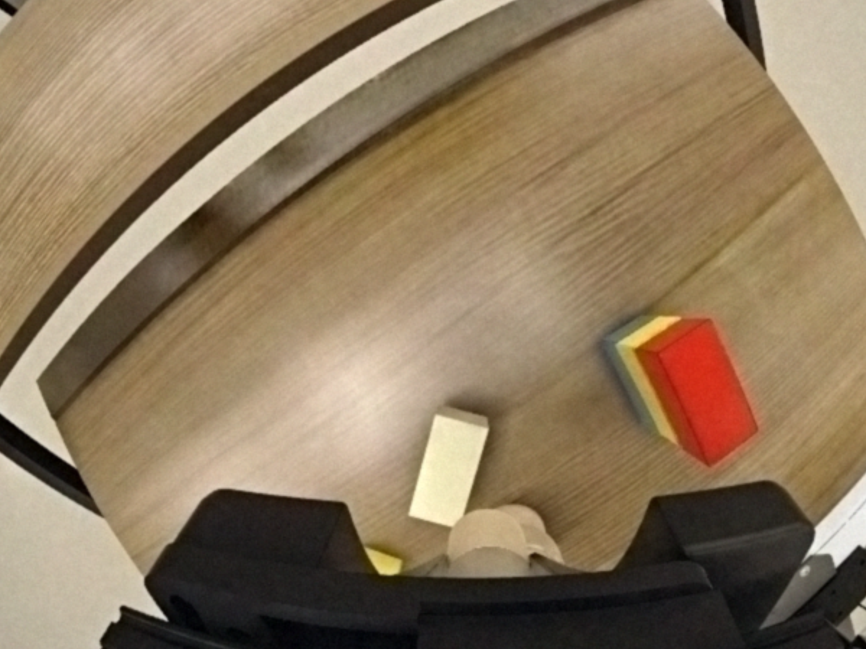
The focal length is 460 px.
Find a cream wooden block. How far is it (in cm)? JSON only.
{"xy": [446, 452], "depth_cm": 23.6}
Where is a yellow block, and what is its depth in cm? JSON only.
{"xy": [632, 359], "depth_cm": 21.7}
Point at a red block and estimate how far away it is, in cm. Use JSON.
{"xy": [687, 400], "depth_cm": 17.8}
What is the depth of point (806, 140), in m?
0.274
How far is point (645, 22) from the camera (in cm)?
27.2
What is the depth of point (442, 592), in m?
0.036
